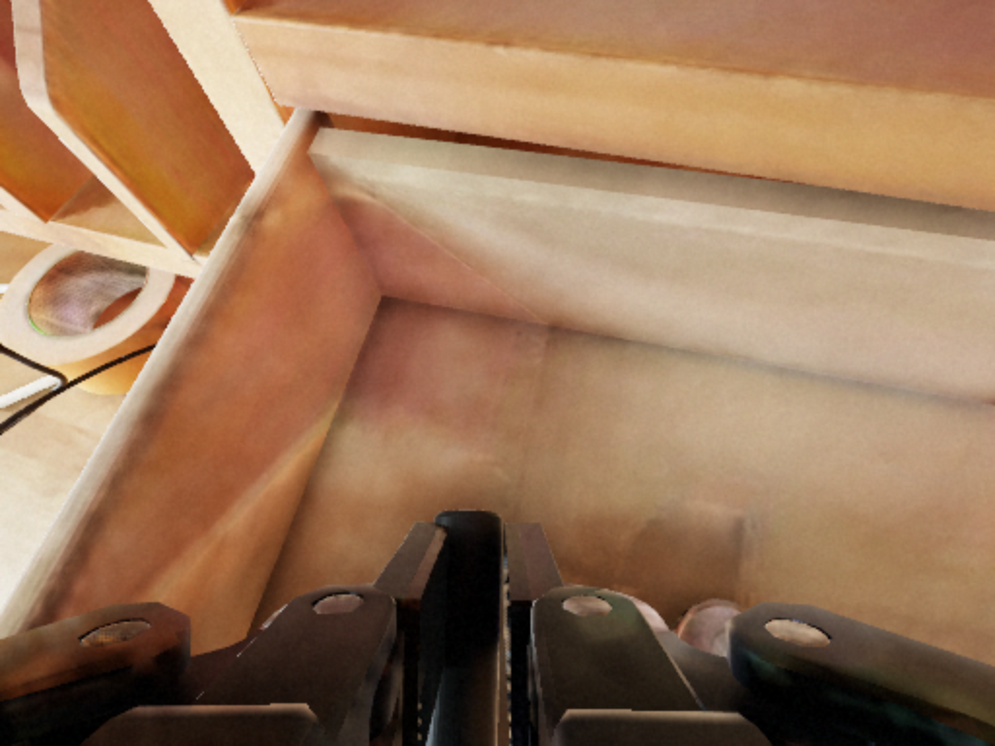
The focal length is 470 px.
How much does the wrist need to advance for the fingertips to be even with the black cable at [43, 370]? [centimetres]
13.9 centimetres.

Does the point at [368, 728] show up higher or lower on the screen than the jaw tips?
Lower.

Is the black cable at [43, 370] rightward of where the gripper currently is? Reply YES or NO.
NO

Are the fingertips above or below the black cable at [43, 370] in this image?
Below.

